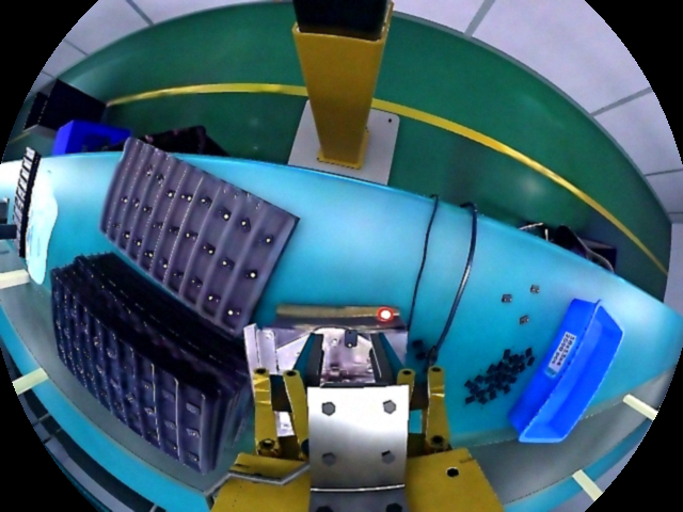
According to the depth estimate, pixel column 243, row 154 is 102.7 cm from the camera.
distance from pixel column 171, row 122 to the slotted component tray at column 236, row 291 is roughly 135.9 cm
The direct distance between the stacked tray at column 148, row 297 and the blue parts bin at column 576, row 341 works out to 71.7 cm.
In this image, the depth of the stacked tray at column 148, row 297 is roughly 28.3 cm.
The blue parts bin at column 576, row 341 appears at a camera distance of 27.0 cm.
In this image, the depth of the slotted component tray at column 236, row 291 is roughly 30.7 cm.
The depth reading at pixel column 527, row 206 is 104.2 cm.
